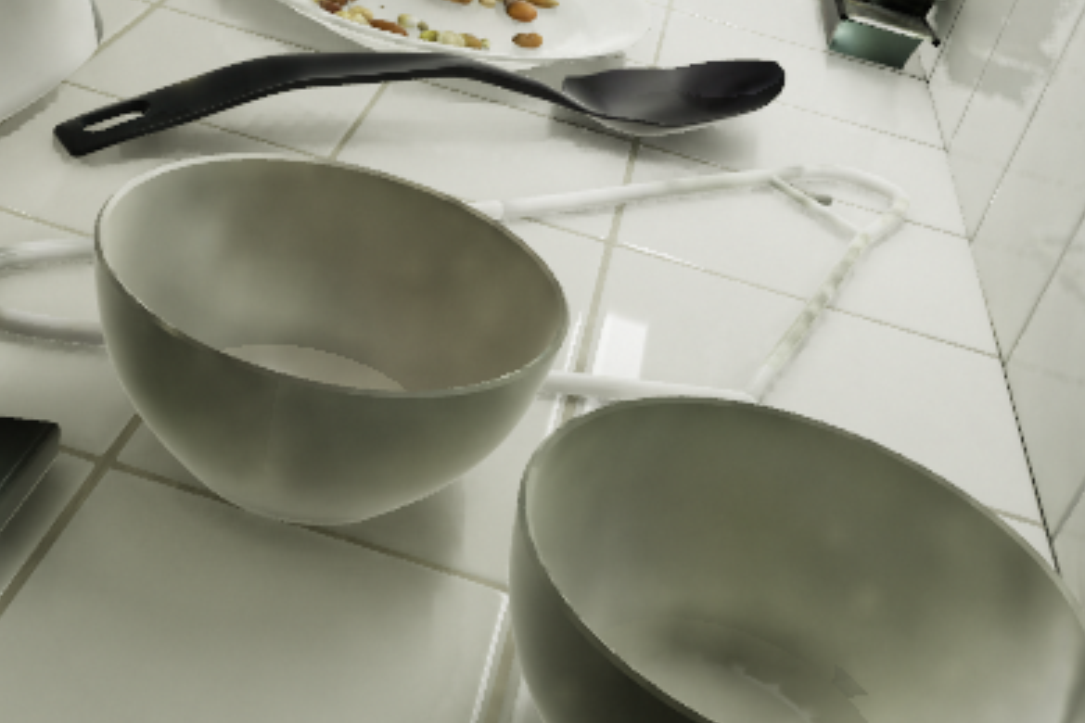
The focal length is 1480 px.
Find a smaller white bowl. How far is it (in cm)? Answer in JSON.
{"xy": [346, 393], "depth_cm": 32.1}
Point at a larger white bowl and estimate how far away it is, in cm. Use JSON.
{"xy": [671, 632], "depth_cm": 35.7}
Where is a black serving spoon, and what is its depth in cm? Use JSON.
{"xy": [644, 107], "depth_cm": 67.1}
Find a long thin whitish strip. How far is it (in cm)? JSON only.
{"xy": [574, 382], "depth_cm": 45.2}
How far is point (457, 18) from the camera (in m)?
0.720
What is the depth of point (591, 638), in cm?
26.7
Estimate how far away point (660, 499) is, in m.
0.356
